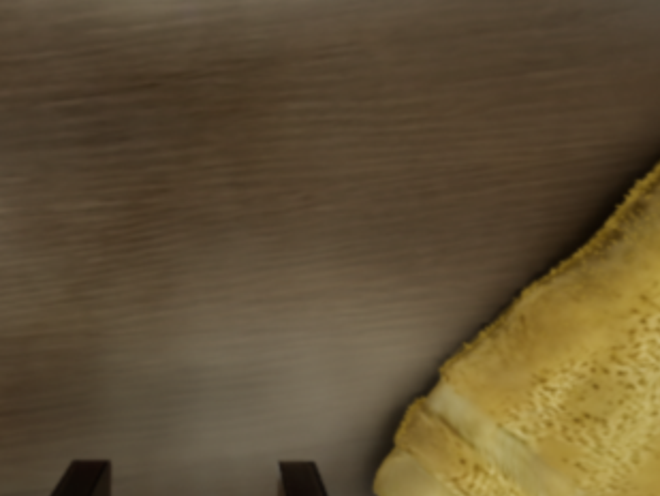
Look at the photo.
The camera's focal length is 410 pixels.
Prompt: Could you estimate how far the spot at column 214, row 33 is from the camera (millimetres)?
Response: 106

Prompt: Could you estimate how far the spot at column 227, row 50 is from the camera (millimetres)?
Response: 109

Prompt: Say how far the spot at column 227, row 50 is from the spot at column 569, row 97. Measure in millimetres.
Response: 106

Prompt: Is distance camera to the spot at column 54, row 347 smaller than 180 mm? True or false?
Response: true

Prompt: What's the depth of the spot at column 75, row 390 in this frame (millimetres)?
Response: 139

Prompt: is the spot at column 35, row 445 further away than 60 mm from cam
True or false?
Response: true

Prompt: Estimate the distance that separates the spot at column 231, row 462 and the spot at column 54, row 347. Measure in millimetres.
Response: 80

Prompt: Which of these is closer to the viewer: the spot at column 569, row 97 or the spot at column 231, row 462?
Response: spot at column 569, row 97

